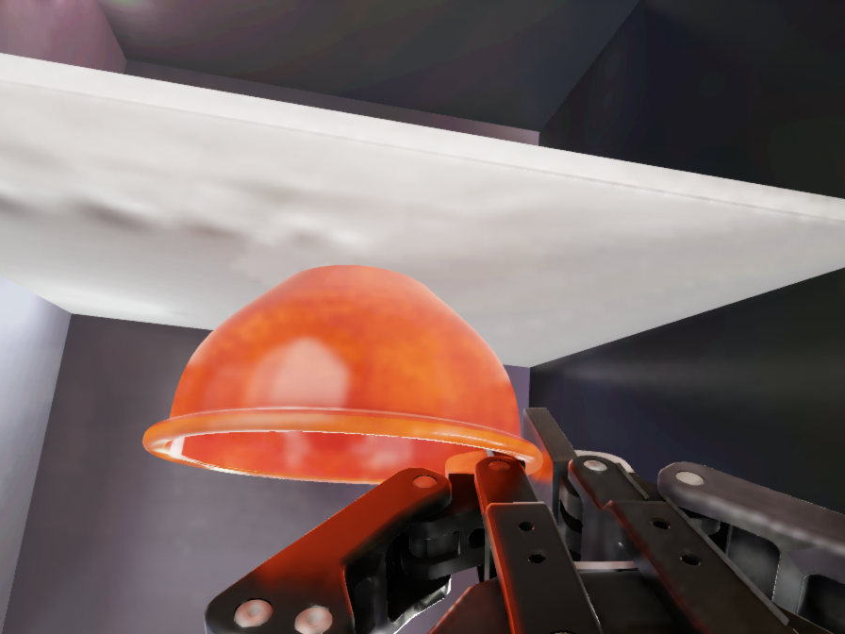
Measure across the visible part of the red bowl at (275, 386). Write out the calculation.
True span ≈ 8.0 cm
Opposite edges: (182, 374), (507, 374)
Span in the image = 507 - 182 = 325 px
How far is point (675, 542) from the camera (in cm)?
8.6
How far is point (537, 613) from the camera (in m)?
0.072
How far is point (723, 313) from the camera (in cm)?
18.9
